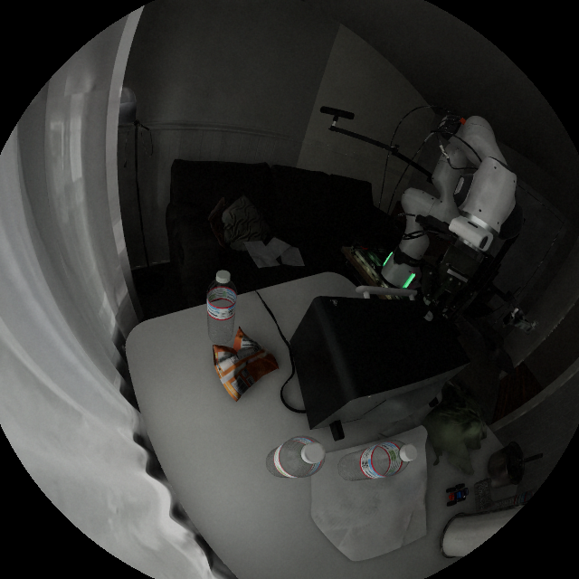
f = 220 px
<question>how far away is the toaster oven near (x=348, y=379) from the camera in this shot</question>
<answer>~28.6 centimetres</answer>
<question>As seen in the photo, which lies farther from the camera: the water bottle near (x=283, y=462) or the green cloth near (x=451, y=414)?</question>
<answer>the green cloth</answer>
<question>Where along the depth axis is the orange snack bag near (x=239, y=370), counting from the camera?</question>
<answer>~42.1 centimetres</answer>
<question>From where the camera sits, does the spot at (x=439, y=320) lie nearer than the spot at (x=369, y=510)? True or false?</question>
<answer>false</answer>
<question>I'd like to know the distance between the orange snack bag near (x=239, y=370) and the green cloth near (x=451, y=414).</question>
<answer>~58.5 centimetres</answer>
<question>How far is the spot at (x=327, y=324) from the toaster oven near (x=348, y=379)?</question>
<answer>~10.4 centimetres</answer>
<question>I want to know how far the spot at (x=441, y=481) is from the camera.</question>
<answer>~30.5 centimetres</answer>
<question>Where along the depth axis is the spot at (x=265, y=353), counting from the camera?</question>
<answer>~47.5 centimetres</answer>
